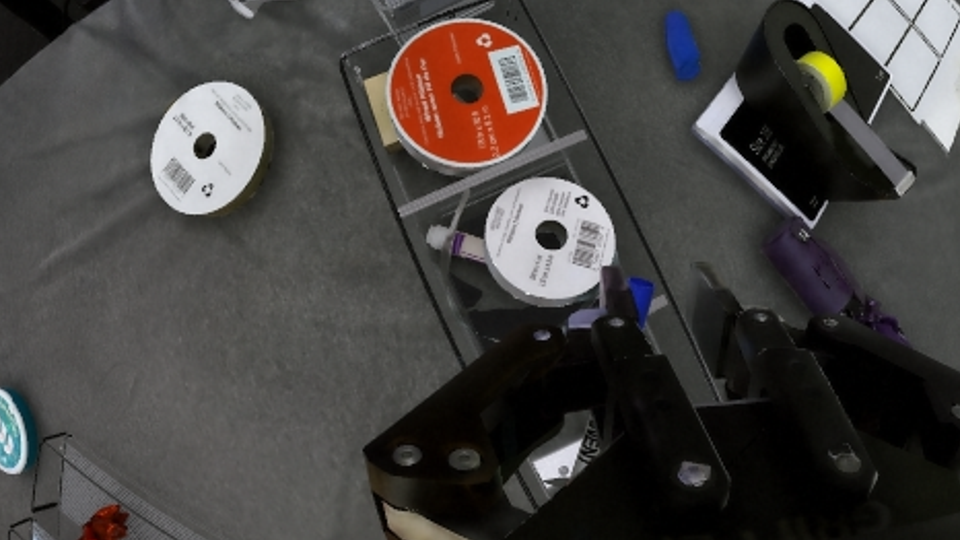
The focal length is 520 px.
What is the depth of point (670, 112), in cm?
37.9
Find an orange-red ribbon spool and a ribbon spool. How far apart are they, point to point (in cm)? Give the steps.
Orange-red ribbon spool: pixel (481, 128), depth ≈ 30.5 cm
Ribbon spool: pixel (567, 213), depth ≈ 32.5 cm
Offset in the image plane ≈ 7.3 cm
Depth offset = 32.5 − 30.5 = 2.0 cm
Total distance = √(offset in the image plane² + depth offset²) = √(7.3² + 2.0²) = 7.6 cm
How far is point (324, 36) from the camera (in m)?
0.352
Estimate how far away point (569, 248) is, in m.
0.315
